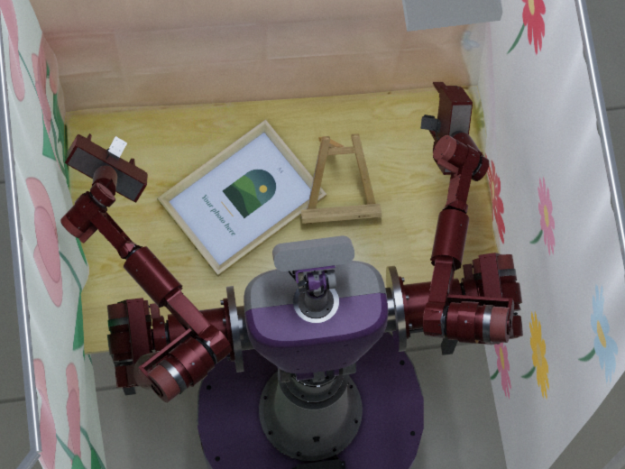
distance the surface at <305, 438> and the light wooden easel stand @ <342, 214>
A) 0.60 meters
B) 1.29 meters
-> A
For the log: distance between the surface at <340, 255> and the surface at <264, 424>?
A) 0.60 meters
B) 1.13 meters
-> B
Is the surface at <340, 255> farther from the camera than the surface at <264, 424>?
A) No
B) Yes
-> A
